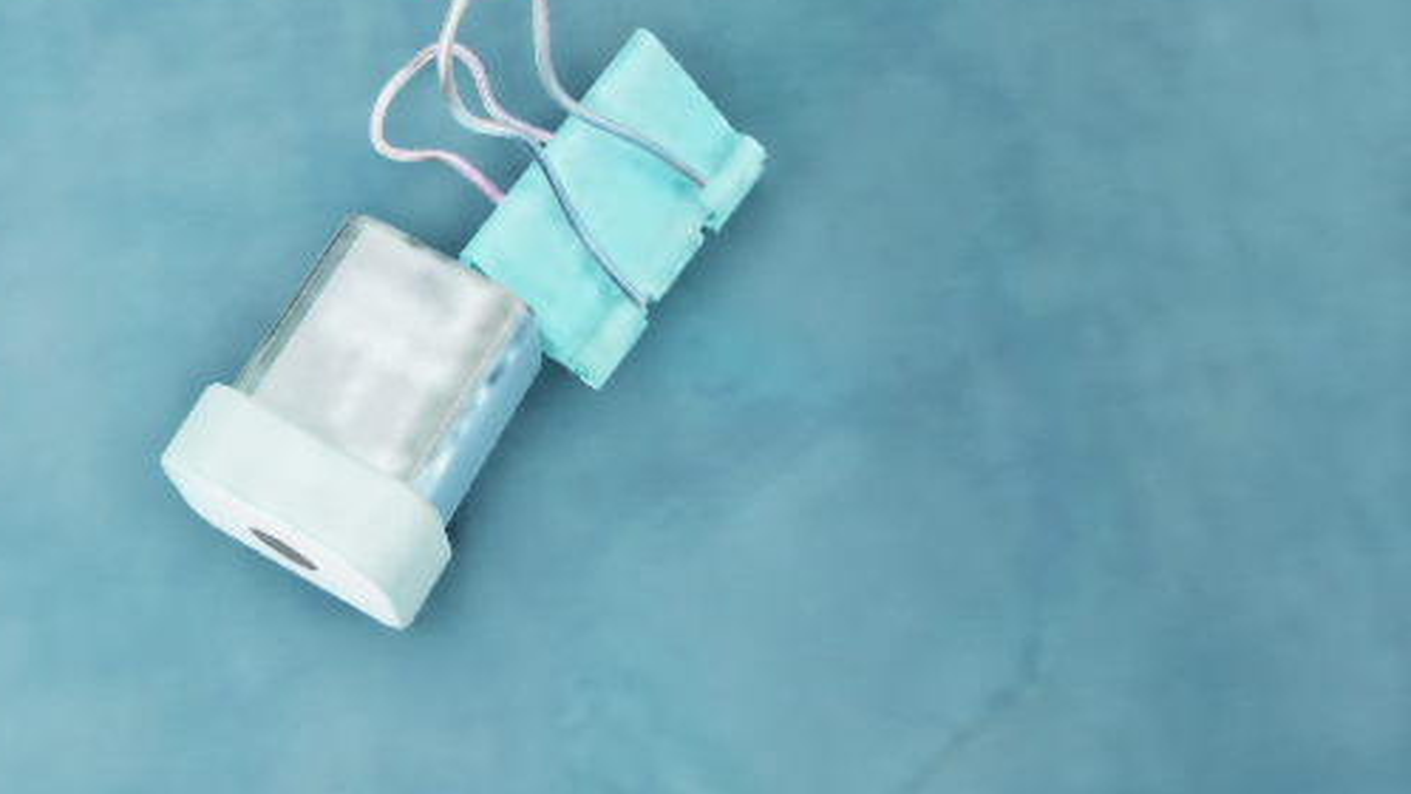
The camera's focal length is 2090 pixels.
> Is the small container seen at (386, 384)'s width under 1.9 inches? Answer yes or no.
Yes
